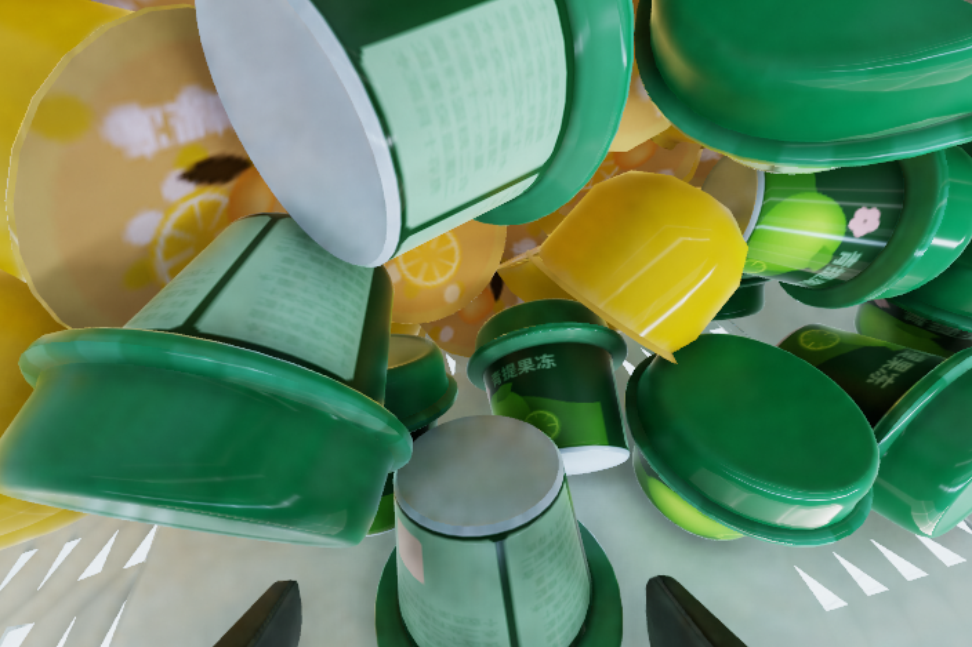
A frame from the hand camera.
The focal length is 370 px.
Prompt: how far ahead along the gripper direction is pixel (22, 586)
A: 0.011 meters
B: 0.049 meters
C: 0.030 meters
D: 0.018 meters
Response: C

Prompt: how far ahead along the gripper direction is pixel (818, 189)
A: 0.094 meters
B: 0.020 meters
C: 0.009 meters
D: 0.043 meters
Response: D

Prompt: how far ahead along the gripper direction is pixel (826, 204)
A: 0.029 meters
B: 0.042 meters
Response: B

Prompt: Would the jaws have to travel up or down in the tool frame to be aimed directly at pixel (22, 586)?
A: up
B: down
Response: B

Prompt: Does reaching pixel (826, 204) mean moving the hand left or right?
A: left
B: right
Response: B

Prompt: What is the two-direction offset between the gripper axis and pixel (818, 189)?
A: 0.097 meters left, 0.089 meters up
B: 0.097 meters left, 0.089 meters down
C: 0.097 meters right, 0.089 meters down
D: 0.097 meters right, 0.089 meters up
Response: D

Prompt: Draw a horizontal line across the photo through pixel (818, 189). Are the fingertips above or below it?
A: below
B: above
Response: A

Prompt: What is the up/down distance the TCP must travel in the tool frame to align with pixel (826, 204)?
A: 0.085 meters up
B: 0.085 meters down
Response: A

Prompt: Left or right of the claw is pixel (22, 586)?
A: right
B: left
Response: B

